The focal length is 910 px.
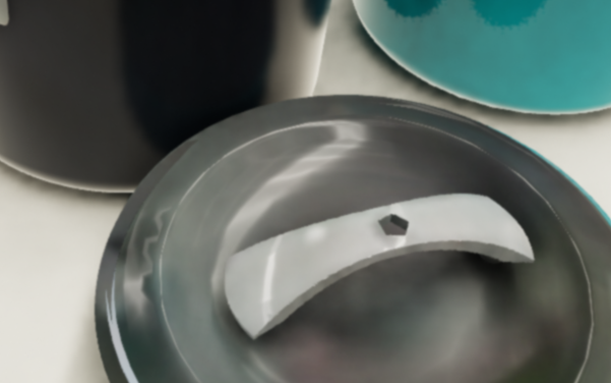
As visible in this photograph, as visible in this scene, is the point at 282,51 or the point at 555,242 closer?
the point at 555,242

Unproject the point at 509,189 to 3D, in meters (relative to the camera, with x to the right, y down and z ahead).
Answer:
(0.045, 0.000, 0.204)

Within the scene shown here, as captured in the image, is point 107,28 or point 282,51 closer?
point 107,28

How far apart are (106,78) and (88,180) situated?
3.5cm

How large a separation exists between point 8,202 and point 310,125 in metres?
0.082

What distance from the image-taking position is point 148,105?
207mm

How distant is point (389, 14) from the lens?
10.49 inches

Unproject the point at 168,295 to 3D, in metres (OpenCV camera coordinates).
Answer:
(-0.026, 0.020, 0.176)

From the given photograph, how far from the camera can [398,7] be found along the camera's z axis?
0.262 m

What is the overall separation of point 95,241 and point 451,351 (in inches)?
3.73

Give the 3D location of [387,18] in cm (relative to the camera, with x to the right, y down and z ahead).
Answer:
(2.4, -5.1, 26.8)

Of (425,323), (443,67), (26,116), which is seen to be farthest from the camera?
(443,67)

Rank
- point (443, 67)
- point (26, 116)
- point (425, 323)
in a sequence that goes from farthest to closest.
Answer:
point (443, 67)
point (26, 116)
point (425, 323)

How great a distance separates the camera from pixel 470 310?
18.6 centimetres

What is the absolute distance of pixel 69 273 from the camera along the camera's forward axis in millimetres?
217

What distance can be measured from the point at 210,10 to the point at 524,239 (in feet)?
0.265

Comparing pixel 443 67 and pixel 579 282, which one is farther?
pixel 443 67

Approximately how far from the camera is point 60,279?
0.708ft

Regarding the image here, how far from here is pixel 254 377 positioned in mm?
170

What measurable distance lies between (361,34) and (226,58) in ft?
0.328

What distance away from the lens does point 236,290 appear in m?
0.172

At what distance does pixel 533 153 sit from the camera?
21.4cm
